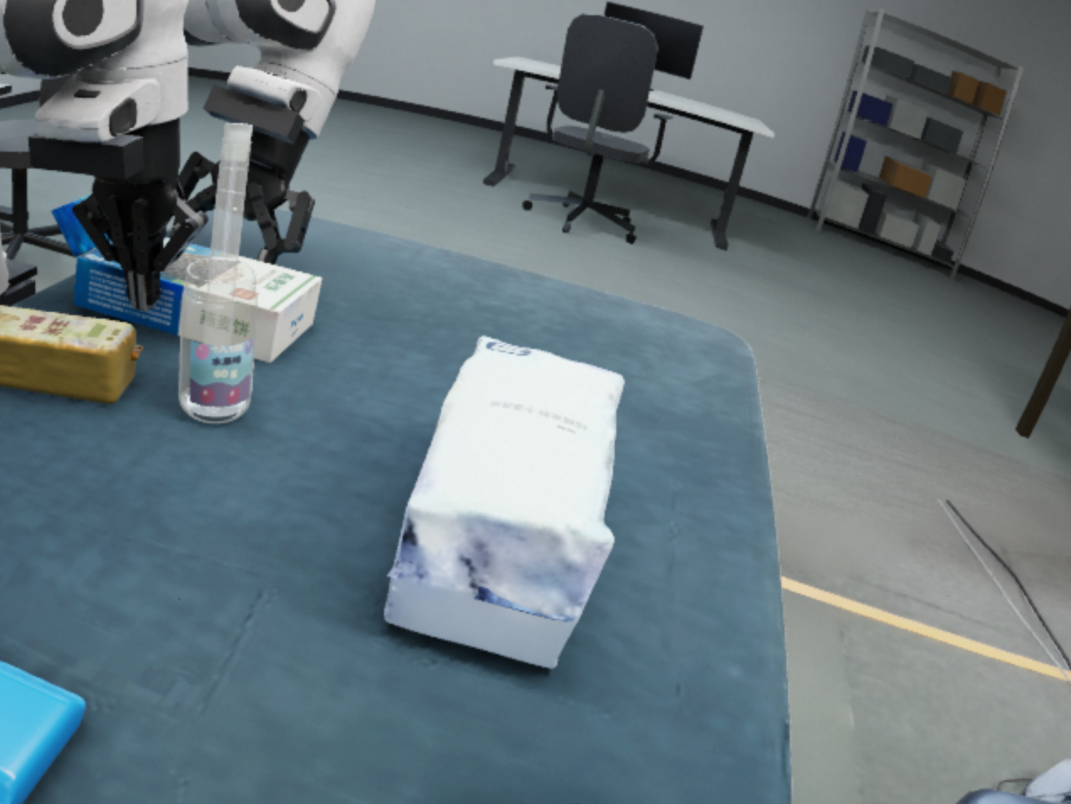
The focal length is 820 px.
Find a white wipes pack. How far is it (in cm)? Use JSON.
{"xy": [492, 563], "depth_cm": 41.0}
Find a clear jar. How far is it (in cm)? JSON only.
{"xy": [229, 319], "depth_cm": 55.4}
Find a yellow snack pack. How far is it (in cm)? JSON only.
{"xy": [58, 356], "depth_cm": 57.2}
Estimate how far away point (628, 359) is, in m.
0.84
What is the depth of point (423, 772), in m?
0.37
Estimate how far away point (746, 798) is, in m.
0.38
